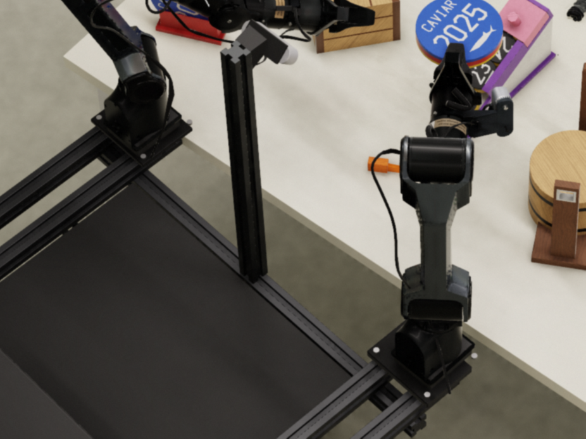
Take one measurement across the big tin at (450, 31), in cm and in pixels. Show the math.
Physical size ≈ 12.7 cm
Endpoints: (415, 31), (503, 31)
Size in the image = 503 − 415 = 88 px
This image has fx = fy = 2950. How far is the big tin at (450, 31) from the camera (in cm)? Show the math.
Distance = focal length × physical size ÷ size in the image = 2950 × 12.7 ÷ 88 = 425.7 cm
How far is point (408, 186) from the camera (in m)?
3.896
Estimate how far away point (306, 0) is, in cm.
435.8
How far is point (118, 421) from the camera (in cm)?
423.3
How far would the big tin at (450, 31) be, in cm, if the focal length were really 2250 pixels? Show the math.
Distance = focal length × physical size ÷ size in the image = 2250 × 12.7 ÷ 88 = 324.7 cm
